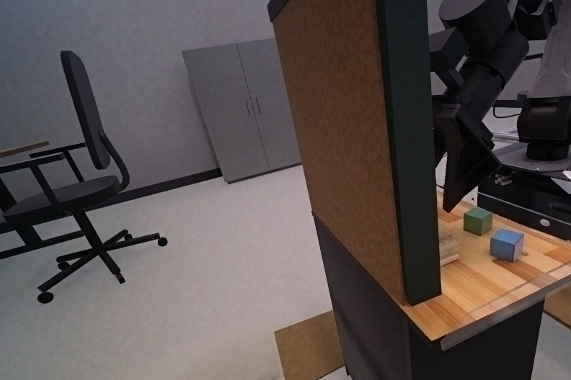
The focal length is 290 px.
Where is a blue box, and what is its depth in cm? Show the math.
Position in the image: (499, 247)
Endpoints: (490, 241), (522, 249)
Apparent span = √((522 − 490)² + (249 − 241)²) = 33 px
Actual span ≈ 4.4 cm
Depth = focal length × actual span ÷ apparent span = 290 × 4.4 ÷ 33 = 38.7 cm
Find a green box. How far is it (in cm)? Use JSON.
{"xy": [483, 219], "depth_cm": 41.8}
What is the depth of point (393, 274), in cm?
33.0
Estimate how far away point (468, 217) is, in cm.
43.3
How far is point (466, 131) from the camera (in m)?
0.30
